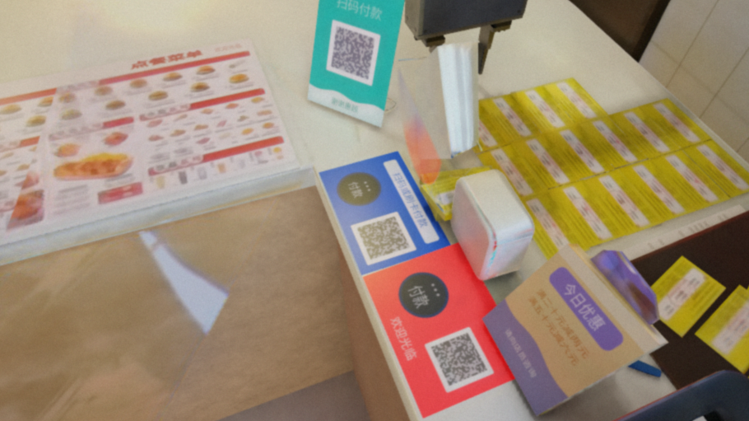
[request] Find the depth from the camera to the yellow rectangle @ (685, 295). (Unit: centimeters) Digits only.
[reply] 51.1
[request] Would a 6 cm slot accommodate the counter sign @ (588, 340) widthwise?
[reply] no
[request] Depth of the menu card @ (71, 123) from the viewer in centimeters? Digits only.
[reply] 62.8
